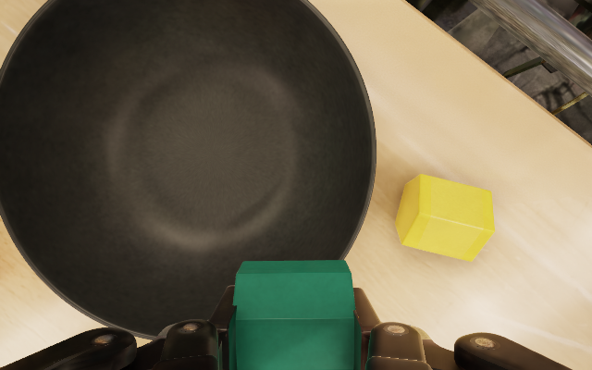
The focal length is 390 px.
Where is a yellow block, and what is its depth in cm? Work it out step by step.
Location: (465, 219)
Edges: (399, 206), (494, 229)
Size in pixels = √((494 - 399)² + (229 - 206)²) = 98 px
Real size ≈ 5.1 cm
Distance from the camera = focal length · real size / size in pixels = 390 · 5.1 / 98 = 20.3 cm
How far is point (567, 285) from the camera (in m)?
0.24
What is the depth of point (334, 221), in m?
0.20
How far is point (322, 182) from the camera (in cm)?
21.5
